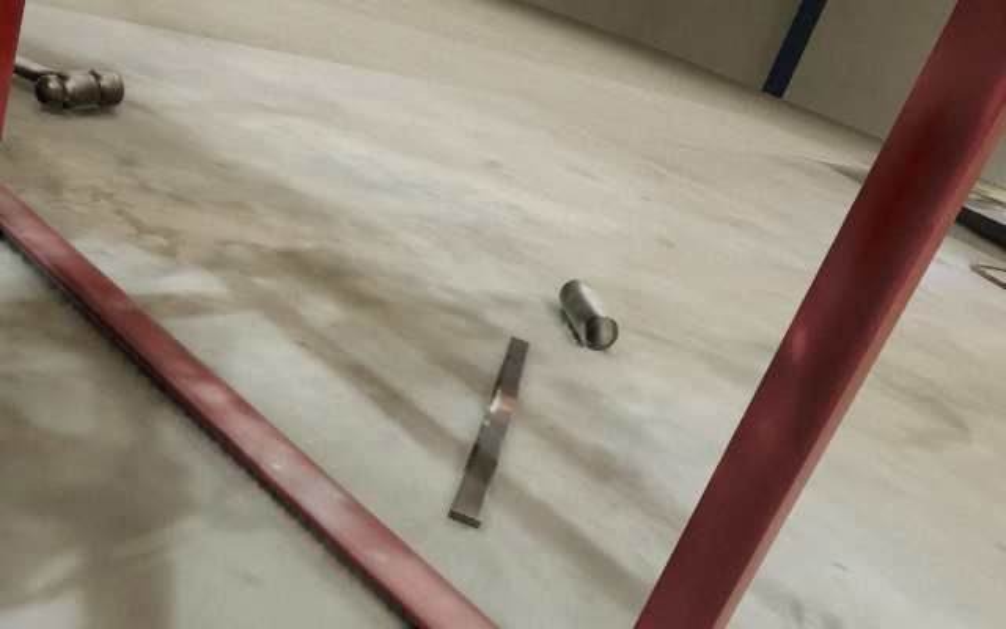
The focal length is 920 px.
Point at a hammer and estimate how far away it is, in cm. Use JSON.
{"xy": [76, 90], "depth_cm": 84.0}
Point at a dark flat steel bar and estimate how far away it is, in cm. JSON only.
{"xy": [488, 459], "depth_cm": 52.3}
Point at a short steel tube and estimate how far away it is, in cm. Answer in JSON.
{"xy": [587, 313], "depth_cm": 76.2}
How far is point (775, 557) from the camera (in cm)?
54.9
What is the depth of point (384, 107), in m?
1.423
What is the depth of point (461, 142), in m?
1.387
